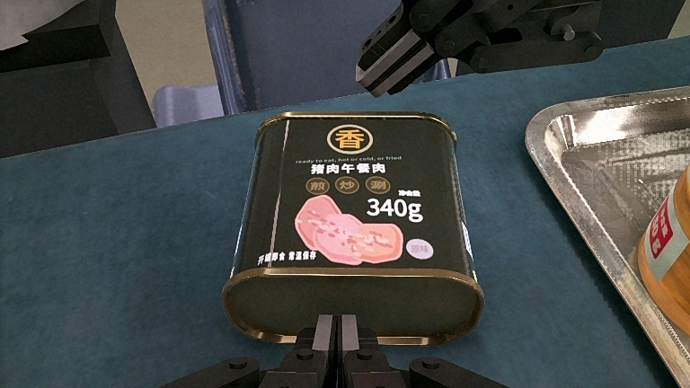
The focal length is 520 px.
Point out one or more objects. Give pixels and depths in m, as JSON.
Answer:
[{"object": "can", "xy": [313, 196], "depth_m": 0.208}]

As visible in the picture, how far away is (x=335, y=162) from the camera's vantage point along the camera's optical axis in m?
0.22

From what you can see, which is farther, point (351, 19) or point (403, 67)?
point (351, 19)

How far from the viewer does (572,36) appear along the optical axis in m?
0.23

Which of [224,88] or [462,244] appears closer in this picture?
[462,244]

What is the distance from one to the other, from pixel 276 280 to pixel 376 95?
11.2 centimetres

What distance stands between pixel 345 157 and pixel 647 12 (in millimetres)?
387

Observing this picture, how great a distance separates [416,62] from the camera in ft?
0.80

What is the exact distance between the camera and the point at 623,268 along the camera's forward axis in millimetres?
223

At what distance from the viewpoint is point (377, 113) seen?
239 mm

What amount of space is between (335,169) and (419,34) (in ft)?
0.25

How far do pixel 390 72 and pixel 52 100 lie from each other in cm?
27.2

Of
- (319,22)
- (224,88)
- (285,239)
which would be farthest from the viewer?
(224,88)

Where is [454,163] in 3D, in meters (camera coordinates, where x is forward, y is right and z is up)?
(0.234, 0.049, 0.014)

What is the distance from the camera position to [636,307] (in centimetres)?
21.1

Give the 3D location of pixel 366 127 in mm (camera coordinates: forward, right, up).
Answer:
(235, 10, 30)

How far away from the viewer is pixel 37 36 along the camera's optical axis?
355mm

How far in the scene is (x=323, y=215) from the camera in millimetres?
201
